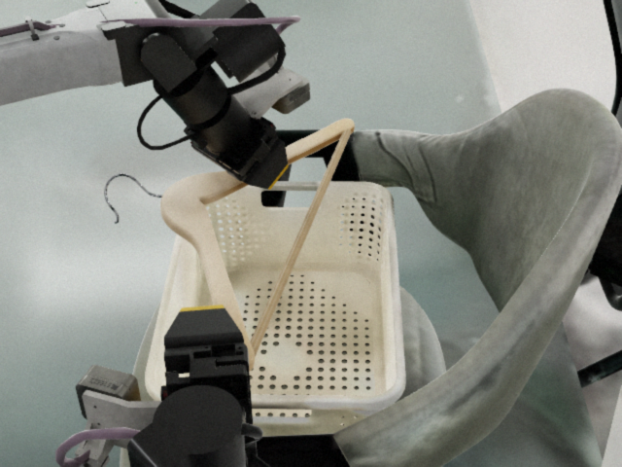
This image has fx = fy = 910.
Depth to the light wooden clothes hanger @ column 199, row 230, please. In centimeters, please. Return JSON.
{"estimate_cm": 91.0}
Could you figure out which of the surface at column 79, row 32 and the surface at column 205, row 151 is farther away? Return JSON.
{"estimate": "surface at column 205, row 151"}
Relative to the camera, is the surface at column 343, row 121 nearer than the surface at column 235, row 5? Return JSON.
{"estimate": false}
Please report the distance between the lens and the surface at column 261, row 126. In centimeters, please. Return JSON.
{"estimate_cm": 94.6}
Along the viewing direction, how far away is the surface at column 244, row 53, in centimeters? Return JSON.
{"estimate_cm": 86.6}
